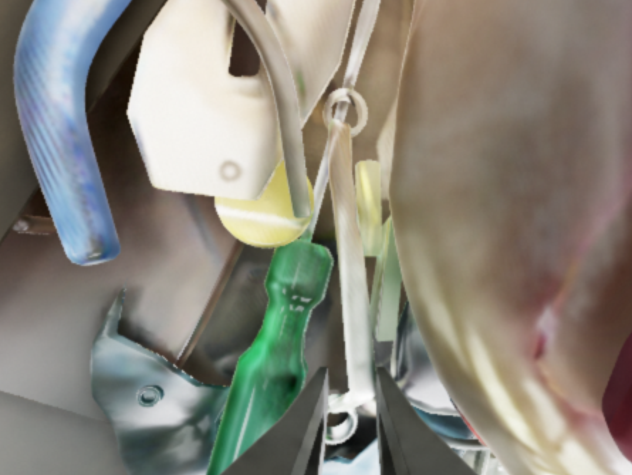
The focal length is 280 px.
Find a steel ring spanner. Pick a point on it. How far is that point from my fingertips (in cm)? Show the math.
Where the fingertips would meet: pixel (352, 380), depth ≈ 10.4 cm
Steel ring spanner: pixel (342, 177), depth ≈ 10.1 cm
Ahead = object depth − fingertip depth = 10.1 − 10.4 = -0.3 cm
Right of the fingertips ≈ -0.3 cm
Down from the fingertips ≈ -7.5 cm
Total distance = √(ahead² + right² + down²) = √((-0.3)² + (-0.3)² + (-7.5)²) = 7.5 cm
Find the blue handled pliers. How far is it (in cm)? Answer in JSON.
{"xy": [63, 178], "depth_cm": 7.3}
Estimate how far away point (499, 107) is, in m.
0.07
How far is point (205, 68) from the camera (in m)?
0.09
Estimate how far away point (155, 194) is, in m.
0.10
